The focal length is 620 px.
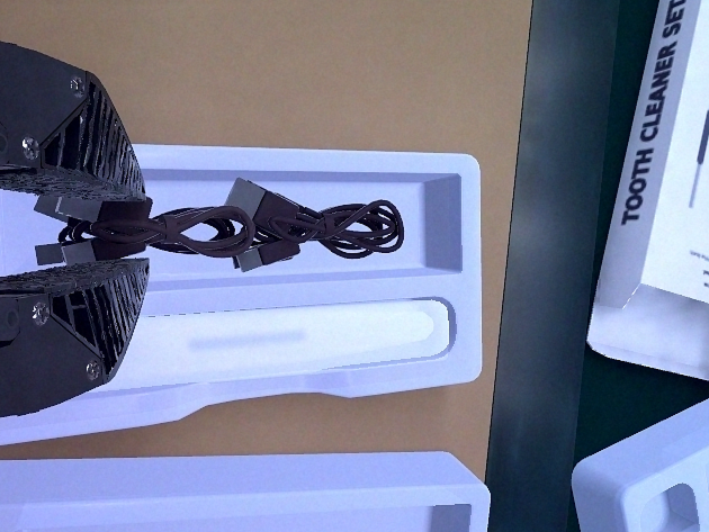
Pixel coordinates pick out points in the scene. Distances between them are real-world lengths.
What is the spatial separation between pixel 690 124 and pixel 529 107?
82 mm

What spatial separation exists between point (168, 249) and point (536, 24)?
20.2 centimetres

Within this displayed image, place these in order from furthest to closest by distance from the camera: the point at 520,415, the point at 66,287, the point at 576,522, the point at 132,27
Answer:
the point at 576,522 → the point at 520,415 → the point at 132,27 → the point at 66,287

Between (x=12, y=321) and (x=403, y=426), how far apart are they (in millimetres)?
195

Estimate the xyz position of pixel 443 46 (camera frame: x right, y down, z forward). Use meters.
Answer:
(0.040, -0.099, 0.278)

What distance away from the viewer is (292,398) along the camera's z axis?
0.259 m

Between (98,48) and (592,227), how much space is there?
24.0 cm

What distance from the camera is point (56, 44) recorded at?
0.219m

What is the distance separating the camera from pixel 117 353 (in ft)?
0.529

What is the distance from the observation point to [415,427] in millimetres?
282

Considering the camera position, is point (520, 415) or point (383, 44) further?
point (520, 415)

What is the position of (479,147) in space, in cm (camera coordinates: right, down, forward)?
(5.8, -5.5, 28.8)

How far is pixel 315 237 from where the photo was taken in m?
0.239

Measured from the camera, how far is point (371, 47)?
0.870 feet

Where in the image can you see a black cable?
[320, 225]

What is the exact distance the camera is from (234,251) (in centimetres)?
21.5

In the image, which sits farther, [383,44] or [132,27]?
[383,44]

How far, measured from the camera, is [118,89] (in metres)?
0.228
